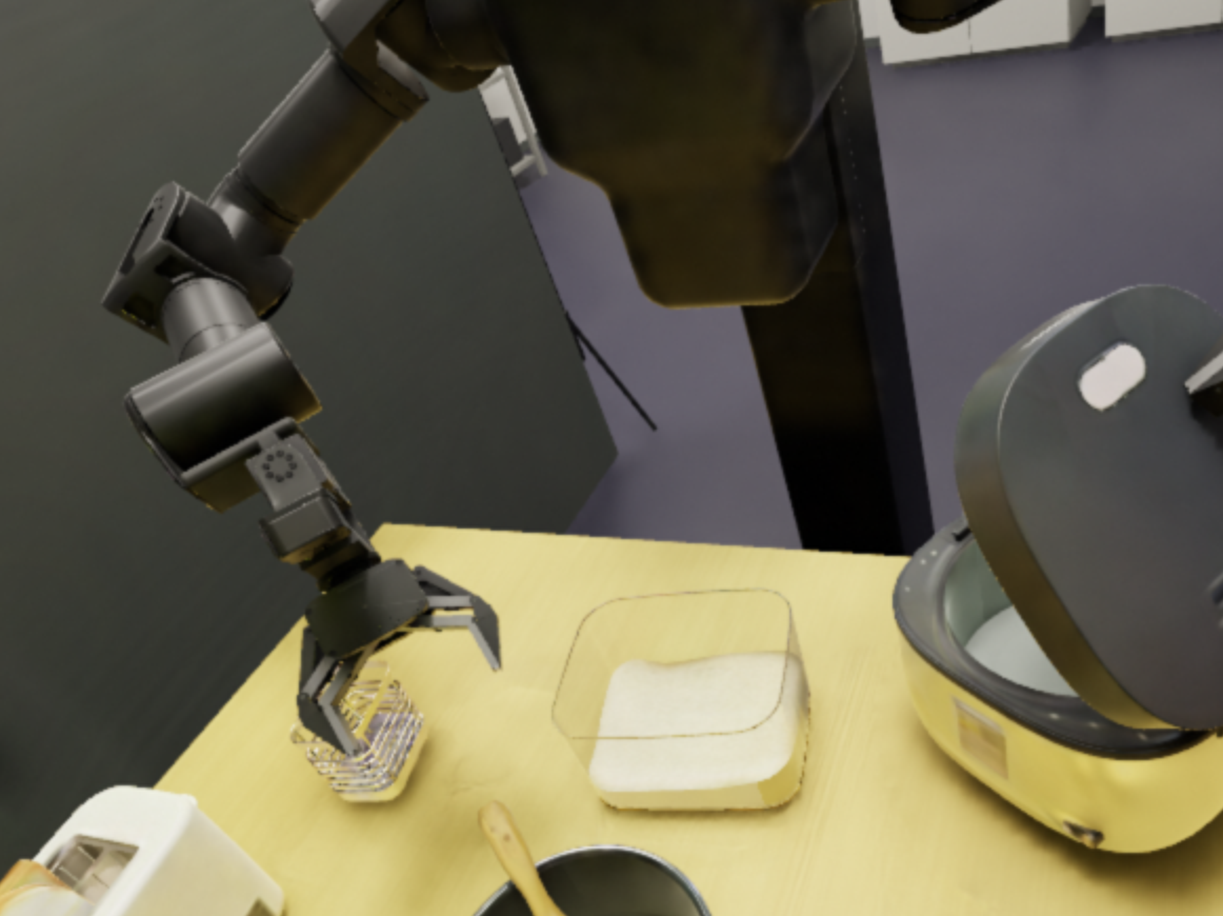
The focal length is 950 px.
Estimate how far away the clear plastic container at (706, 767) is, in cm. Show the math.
Actual size ≈ 22.8 cm
Edge pixels: (554, 699), (810, 699)
Apparent size = 810 - 554 = 256 px
Depth = focal length · actual size / apparent size = 950 · 22.8 / 256 = 84.6 cm
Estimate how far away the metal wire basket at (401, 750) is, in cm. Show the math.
Actual size ≈ 11.5 cm
Edge pixels: (322, 778), (414, 702)
Apparent size = √((414 - 322)² + (778 - 702)²) = 119 px
Depth = focal length · actual size / apparent size = 950 · 11.5 / 119 = 91.8 cm
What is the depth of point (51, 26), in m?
1.315
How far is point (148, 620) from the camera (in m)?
1.464
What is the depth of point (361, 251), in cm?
182.1
